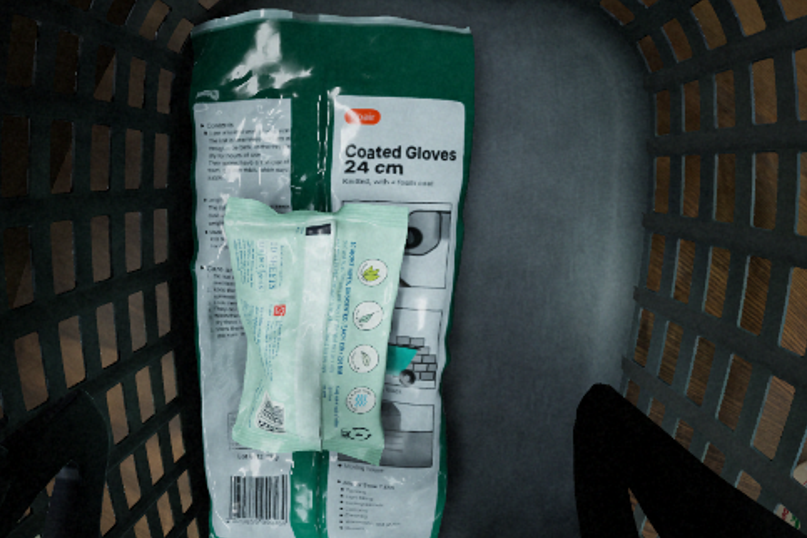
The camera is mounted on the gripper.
The lateral correction needed for the grey plastic basket at (x=528, y=211) is to the right.
The horizontal offset in the image from the tool tip to point (x=453, y=67) is 0.049 meters to the right.
The gripper's remaining advance to be level with the grey plastic basket at (x=528, y=211) is 0.143 meters.
